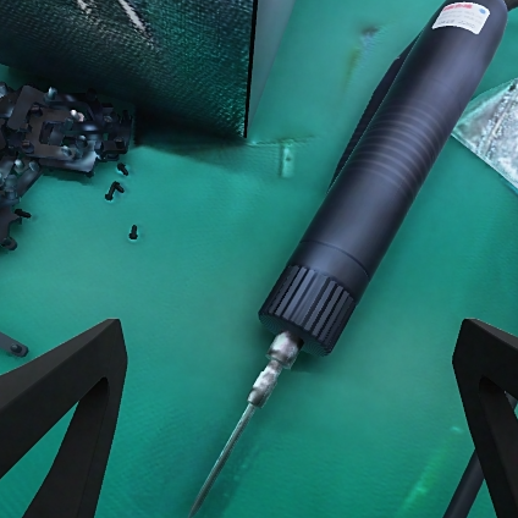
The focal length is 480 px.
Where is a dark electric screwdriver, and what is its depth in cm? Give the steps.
Location: (396, 124)
Edge pixels: (303, 235), (374, 274)
Apparent size = √((374 - 303)² + (274 - 235)²) = 81 px
Physical size ≈ 3.2 cm
Distance from the camera = focal length × physical size / apparent size = 480 × 3.2 / 81 = 19.0 cm
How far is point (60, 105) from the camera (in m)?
0.209
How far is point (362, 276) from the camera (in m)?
0.181
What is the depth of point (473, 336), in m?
0.109
